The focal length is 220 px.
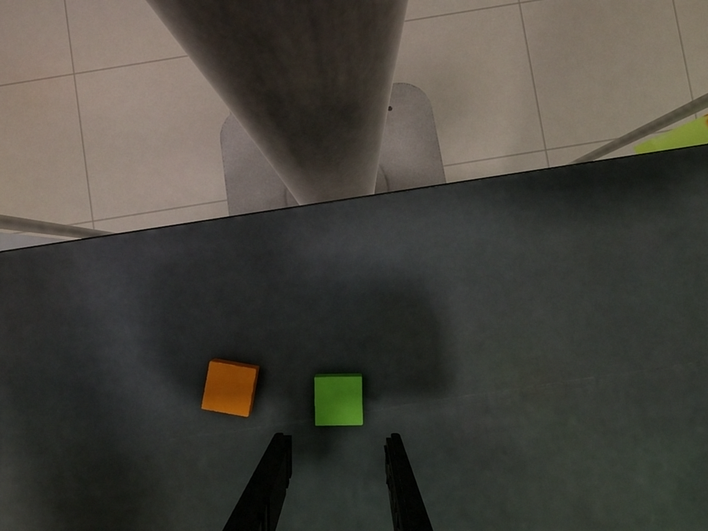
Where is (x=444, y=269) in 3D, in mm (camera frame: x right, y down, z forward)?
(52, 2, 128)

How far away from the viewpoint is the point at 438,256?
0.128 m

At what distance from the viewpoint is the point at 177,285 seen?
0.129m

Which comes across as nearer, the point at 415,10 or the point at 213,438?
the point at 213,438

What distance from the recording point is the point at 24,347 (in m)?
0.128

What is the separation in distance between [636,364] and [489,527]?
0.123 meters

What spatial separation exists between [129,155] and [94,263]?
3.755ft

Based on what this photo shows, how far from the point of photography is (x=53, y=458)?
0.127m

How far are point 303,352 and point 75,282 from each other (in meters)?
0.138

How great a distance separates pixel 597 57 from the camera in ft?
2.891

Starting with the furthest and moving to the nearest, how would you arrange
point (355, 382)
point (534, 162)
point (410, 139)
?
point (534, 162) > point (410, 139) > point (355, 382)

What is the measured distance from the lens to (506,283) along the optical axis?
12.7 centimetres

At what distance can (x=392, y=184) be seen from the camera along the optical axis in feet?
1.837

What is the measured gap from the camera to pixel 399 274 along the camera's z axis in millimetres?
128

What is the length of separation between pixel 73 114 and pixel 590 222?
1.576m

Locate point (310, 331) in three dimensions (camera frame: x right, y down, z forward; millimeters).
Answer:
(-25, 38, 128)

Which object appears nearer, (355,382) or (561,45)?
(355,382)
